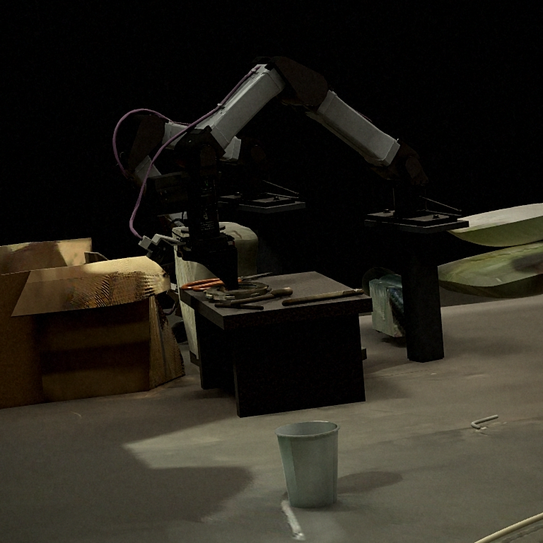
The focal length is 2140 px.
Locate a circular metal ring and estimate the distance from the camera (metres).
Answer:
(216, 290), 3.885 metres

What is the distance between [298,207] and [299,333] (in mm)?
869

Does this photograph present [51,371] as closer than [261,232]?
Yes

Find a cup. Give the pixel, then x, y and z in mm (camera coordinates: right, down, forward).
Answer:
(310, 483), at (55, 305, 3072)

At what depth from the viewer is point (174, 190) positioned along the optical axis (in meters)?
3.853

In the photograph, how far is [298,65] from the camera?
393.8cm

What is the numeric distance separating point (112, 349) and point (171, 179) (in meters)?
0.411

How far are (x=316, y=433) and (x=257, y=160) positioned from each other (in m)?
1.559

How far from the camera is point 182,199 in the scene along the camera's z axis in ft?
12.652

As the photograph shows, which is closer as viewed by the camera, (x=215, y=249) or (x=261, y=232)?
(x=215, y=249)

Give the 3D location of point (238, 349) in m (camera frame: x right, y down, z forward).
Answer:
(-0.058, 0.137, 3.747)

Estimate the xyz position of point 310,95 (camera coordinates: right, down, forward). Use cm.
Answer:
(7.3, -32.5, 395.6)

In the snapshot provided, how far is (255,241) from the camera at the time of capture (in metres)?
4.226

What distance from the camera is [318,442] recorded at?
10.038ft

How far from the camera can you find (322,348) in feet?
12.410

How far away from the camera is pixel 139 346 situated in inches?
161.24

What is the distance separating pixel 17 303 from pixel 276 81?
0.640m

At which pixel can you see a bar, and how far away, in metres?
[305, 300], 3.758 metres

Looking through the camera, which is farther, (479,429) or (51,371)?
(51,371)

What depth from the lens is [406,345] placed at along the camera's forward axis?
419.1 centimetres
